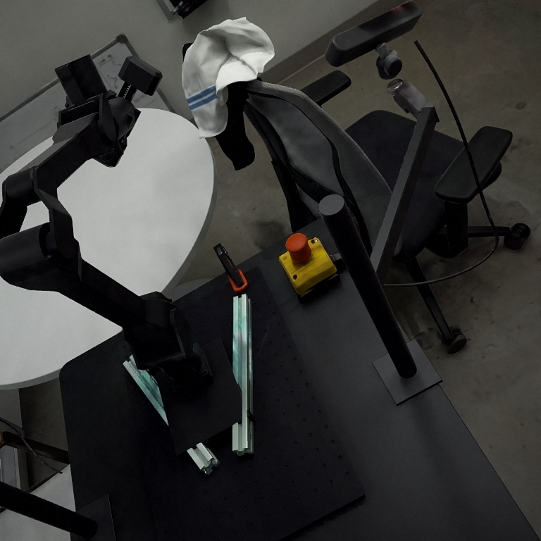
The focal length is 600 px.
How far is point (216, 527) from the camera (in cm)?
84.8
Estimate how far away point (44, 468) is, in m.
2.09
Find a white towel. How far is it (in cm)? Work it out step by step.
Pixel: (215, 60)
Endpoints: (191, 111), (250, 22)
Apparent size = sqrt((250 - 191)^2 + (111 - 22)^2) = 107 px
Physical size ≈ 21.2 cm
Depth = focal length * physical size / apparent size = 600 * 21.2 / 107 = 118.9 cm
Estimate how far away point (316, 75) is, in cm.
275.4
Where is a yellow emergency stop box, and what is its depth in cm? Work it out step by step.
Pixel: (305, 255)
Endpoints: (286, 275), (328, 253)
Apparent size = sqrt((328 - 286)^2 + (275 - 253)^2) = 47 px
Physical size ≈ 8.2 cm
Depth = focal length * physical size / apparent size = 600 * 8.2 / 47 = 104.7 cm
